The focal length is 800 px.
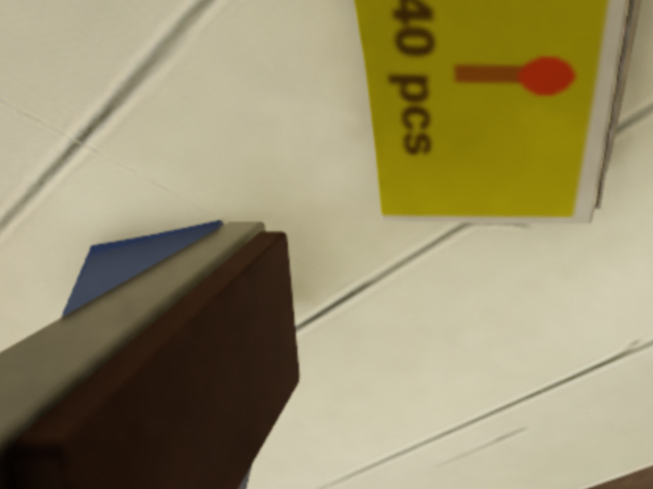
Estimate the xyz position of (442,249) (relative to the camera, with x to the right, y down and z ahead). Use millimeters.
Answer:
(22, 1, 148)

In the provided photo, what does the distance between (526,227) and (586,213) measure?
0.96 inches

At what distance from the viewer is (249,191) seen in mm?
145

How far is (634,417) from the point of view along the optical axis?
17.9 cm

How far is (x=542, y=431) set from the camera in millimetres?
188

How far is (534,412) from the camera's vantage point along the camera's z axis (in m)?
0.183

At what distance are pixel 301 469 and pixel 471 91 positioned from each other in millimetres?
141

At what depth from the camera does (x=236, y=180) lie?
144 mm

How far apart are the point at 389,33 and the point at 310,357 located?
0.307 ft

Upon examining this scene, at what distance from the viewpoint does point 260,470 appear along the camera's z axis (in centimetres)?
22.0

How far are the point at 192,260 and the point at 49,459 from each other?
1.45 inches

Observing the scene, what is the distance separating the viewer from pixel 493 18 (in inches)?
3.82

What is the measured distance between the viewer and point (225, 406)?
0.257 ft

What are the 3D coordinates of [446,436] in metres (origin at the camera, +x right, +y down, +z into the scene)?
(0.030, 0.048, 0.196)

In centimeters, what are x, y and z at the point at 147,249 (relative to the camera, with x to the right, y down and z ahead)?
(-3.1, 0.1, 15.4)

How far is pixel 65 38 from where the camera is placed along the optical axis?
5.07 inches
